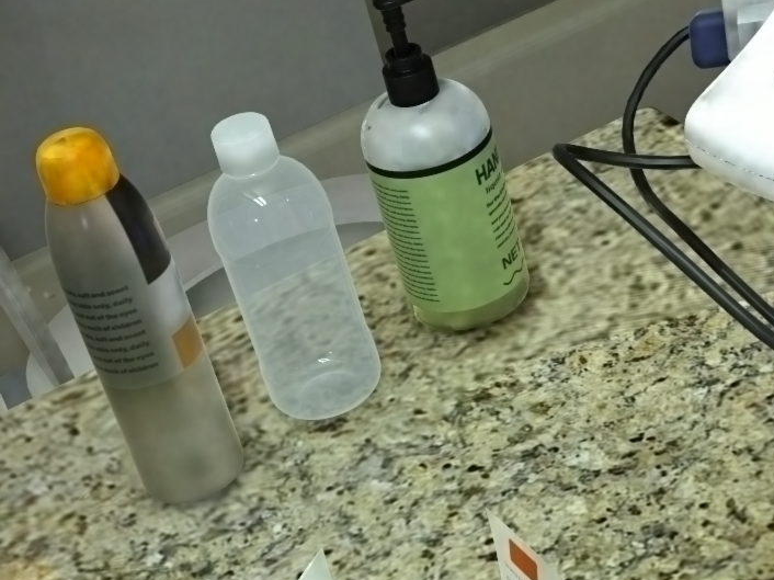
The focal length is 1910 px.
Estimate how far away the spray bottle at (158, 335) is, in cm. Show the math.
True size ≈ 5.2 cm
Edges: (92, 360), (196, 322)
Size in the image = sqrt((196 - 92)^2 + (360 - 322)^2) = 111 px
Distance from the camera = focal length * true size / size in the image = 1910 * 5.2 / 111 = 89.5 cm
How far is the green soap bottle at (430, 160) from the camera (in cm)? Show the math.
True size ≈ 6.6 cm
Edges: (369, 177), (495, 144)
Size in the image = sqrt((495 - 369)^2 + (177 - 144)^2) = 130 px
Distance from the camera = focal length * true size / size in the image = 1910 * 6.6 / 130 = 97.0 cm
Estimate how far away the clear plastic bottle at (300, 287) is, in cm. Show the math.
True size ≈ 5.8 cm
Edges: (239, 308), (349, 271)
Size in the image = sqrt((349 - 239)^2 + (308 - 271)^2) = 116 px
Distance from the camera = focal length * true size / size in the image = 1910 * 5.8 / 116 = 95.5 cm
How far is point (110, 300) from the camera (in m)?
0.877
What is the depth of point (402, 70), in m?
0.951
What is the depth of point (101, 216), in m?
0.860
